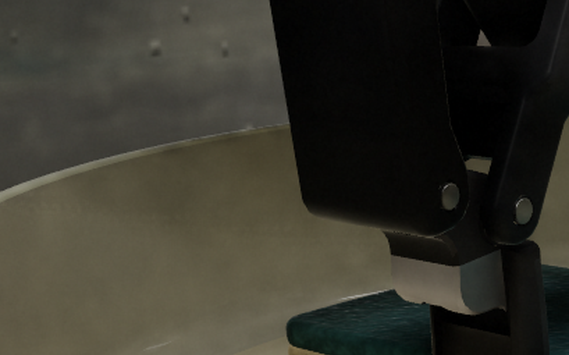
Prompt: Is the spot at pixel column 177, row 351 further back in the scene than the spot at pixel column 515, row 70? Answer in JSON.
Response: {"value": true}

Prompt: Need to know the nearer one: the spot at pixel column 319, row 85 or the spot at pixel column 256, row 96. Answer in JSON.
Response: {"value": "spot at pixel column 319, row 85"}

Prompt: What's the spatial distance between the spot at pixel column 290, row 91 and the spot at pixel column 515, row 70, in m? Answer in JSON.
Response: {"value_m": 0.039}

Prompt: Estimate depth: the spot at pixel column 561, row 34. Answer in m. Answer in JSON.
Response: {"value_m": 0.221}

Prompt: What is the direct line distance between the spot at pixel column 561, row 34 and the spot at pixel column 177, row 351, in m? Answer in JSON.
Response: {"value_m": 0.143}

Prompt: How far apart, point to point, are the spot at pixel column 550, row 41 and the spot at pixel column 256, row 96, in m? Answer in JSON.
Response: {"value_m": 0.211}

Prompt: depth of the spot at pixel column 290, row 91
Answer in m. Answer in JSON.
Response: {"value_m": 0.220}

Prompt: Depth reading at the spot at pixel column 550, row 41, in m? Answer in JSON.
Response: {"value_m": 0.222}

